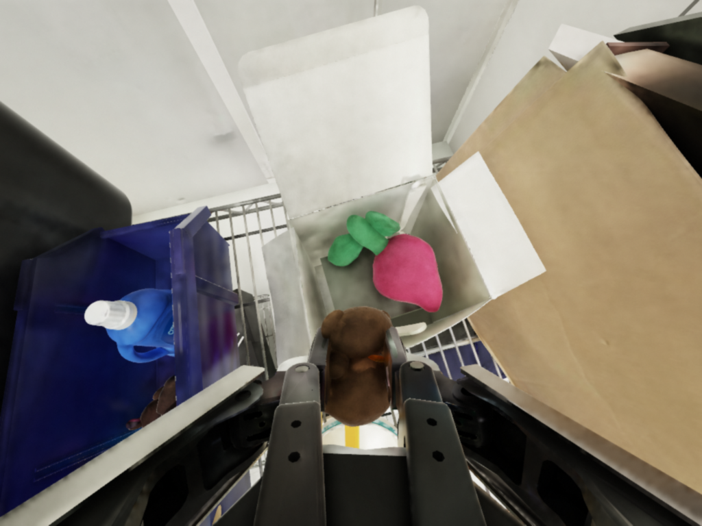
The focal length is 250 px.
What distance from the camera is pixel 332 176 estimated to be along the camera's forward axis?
212mm

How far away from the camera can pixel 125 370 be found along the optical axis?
265 mm

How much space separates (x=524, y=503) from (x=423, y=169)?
22.4 cm

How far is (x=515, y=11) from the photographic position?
29.95 inches

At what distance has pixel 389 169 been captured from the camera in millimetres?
223

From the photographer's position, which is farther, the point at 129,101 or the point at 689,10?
the point at 129,101

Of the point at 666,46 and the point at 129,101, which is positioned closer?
the point at 666,46

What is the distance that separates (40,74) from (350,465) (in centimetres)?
108.4

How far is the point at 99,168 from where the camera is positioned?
908mm

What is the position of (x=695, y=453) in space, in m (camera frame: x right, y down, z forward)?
(0.221, 0.122, 0.162)

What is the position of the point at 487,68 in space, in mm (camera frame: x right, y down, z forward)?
(498, -711, 922)

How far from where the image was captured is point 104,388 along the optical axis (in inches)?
9.50

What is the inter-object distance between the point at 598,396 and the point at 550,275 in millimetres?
104

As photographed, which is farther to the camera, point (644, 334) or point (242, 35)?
point (242, 35)

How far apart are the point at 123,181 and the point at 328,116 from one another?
1.206 m

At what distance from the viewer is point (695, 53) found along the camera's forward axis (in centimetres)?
16.4

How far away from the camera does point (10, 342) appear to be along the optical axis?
8.15 inches

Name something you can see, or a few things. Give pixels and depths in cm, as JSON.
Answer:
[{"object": "pink toy radish", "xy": [413, 268], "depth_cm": 21.5}, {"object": "blue detergent bottle", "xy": [127, 318], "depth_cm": 21.1}, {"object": "brown plush toy", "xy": [361, 335], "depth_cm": 11.9}]
